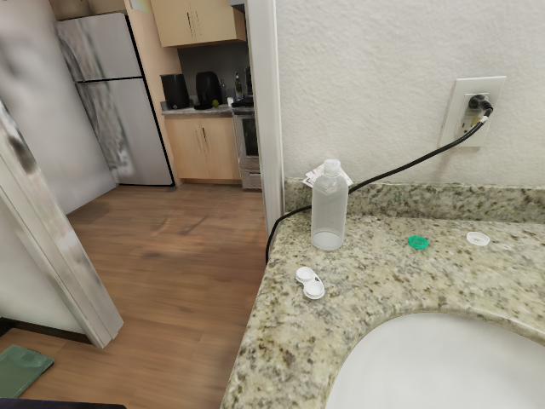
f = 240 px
Seen from the camera, the clear plastic bottle near <329, 193> lies at a depth of 15.5 in.
In camera coordinates, the green round cap near <411, 241> has a depth of 18.1 in.
The camera sees the black power cord near <478, 103> at a depth of 15.6 in.
From the look of it, the small white round cap near <485, 239> is 17.6 in from the camera.
In this image, the depth of pixel <228, 386> is roughly 10.6 in.
When pixel <333, 13> and pixel <147, 407> are compared by distance to the camera, the closer is pixel <333, 13>.
Of pixel <296, 146> and pixel <176, 335>, the one farther from the camera is pixel <176, 335>.
